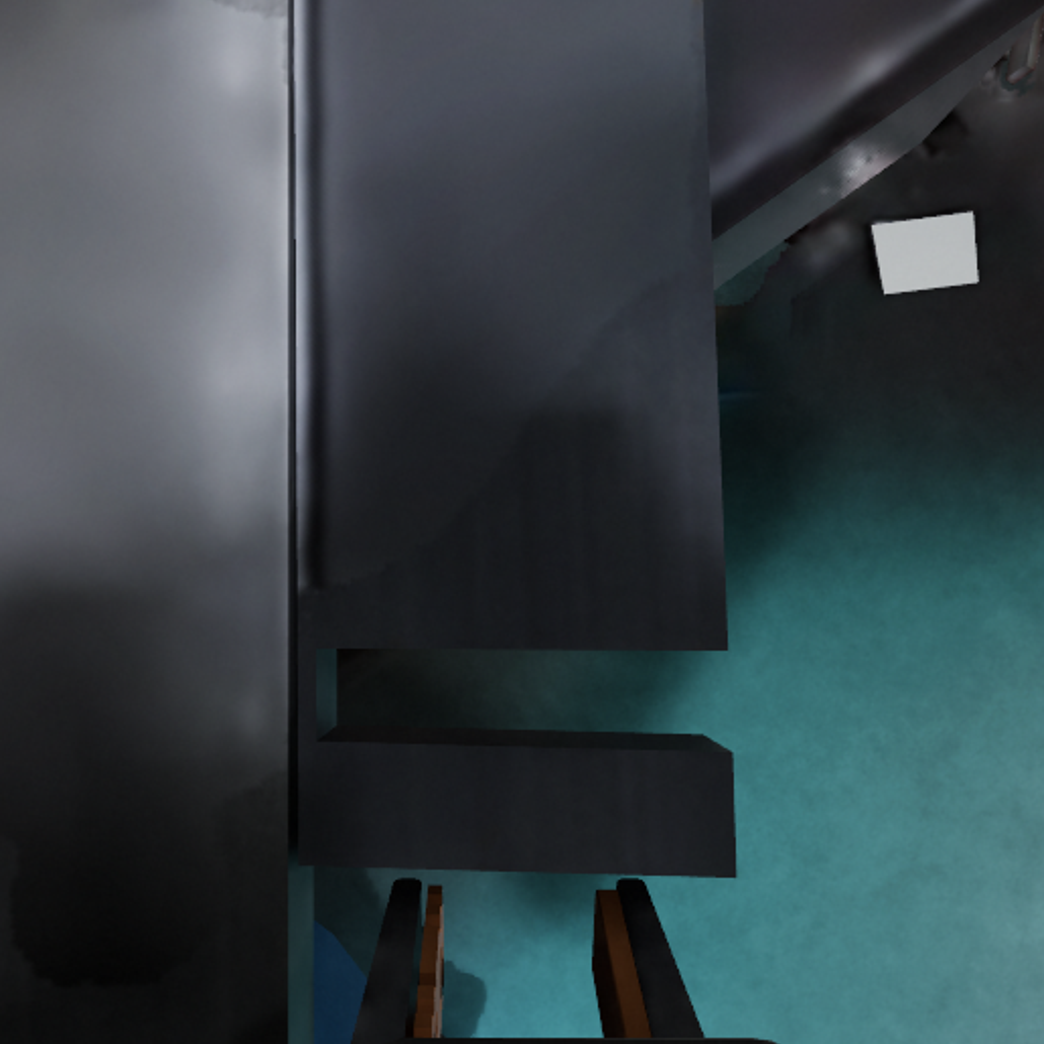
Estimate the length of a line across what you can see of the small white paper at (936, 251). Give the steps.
Real span ~ 10.6 cm
Edge pixels: (878, 259), (975, 247)
Span in the image = sqrt((975 - 878)**2 + (259 - 247)**2) = 98 px
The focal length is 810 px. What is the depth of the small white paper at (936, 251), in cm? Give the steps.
Depth = focal length * real span / span in the image = 810 * 10.6 / 98 = 87.6 cm
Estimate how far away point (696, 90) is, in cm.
10.8
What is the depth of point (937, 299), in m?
0.881
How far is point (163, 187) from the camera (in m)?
0.108
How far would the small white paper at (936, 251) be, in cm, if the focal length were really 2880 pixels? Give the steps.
Depth = focal length * real span / span in the image = 2880 * 10.6 / 98 = 311.5 cm
